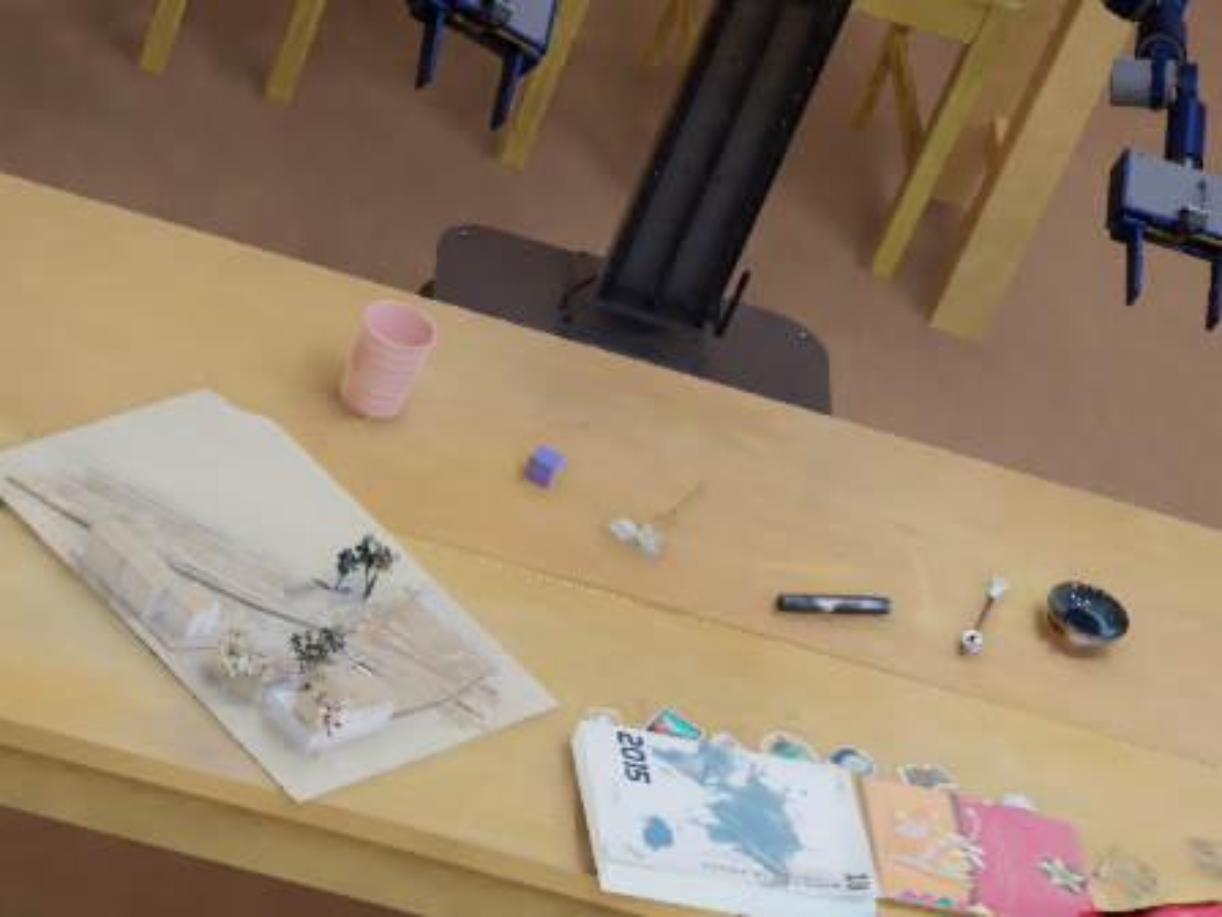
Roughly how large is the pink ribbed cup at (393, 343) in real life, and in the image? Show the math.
True size ≈ 12.2 cm
Opposite edges: (370, 417), (406, 303)
Apparent size = √((406 − 370)² + (417 − 303)²) = 120 px
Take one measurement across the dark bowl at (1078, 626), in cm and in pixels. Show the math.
True size ≈ 9.1 cm
Opposite edges: (1044, 603), (1126, 630)
Apparent size = √((1126 − 1044)² + (630 − 603)²) = 86 px
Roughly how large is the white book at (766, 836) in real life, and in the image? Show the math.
True size ≈ 28.4 cm
Opposite edges: (584, 803), (869, 855)
Apparent size = √((869 − 584)² + (855 − 803)²) = 290 px
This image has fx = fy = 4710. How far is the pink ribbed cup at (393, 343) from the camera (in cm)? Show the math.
Depth = focal length × true size / apparent size = 4710 × 12.2 / 120 = 478.9 cm
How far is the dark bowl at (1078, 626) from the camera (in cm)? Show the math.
Depth = focal length × true size / apparent size = 4710 × 9.1 / 86 = 498.4 cm
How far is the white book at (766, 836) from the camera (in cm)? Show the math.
Depth = focal length × true size / apparent size = 4710 × 28.4 / 290 = 461.3 cm
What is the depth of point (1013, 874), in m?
4.60
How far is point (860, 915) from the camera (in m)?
4.46
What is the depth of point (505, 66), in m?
4.97
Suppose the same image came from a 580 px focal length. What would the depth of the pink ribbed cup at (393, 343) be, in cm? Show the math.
Depth = focal length × true size / apparent size = 580 × 12.2 / 120 = 59.0 cm
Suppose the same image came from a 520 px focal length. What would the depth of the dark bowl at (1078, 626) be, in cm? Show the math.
Depth = focal length × true size / apparent size = 520 × 9.1 / 86 = 55.0 cm
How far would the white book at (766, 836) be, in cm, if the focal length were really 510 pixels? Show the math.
Depth = focal length × true size / apparent size = 510 × 28.4 / 290 = 49.9 cm
